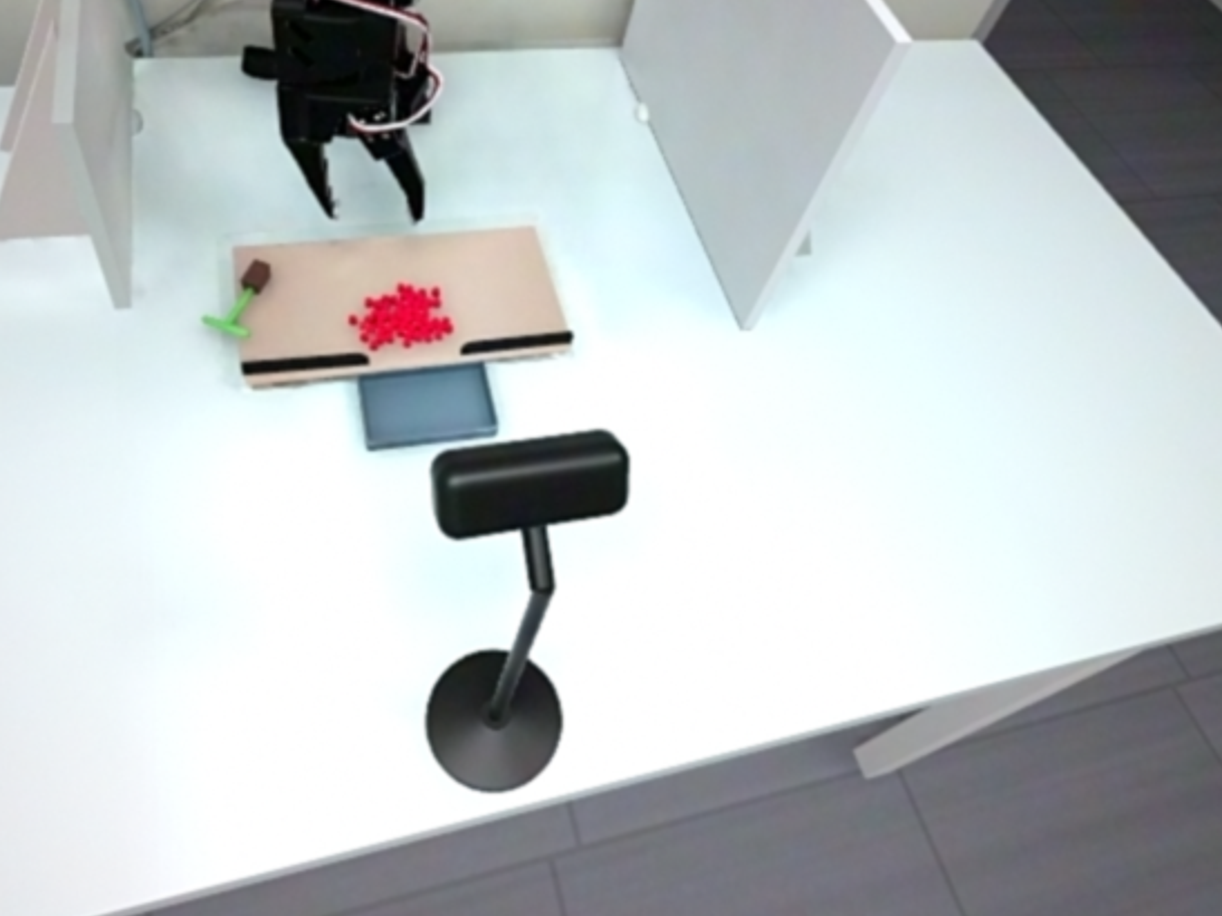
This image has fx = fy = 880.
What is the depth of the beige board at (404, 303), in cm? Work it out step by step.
Actual size ≈ 21.2 cm
Endpoints: (239, 316), (555, 293)
Size in the image = √((555 − 239)² + (316 − 293)²) = 317 px
Depth = focal length × actual size ÷ size in the image = 880 × 21.2 ÷ 317 = 58.9 cm
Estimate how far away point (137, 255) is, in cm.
60.5
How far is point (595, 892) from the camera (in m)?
1.073
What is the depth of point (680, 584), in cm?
52.4
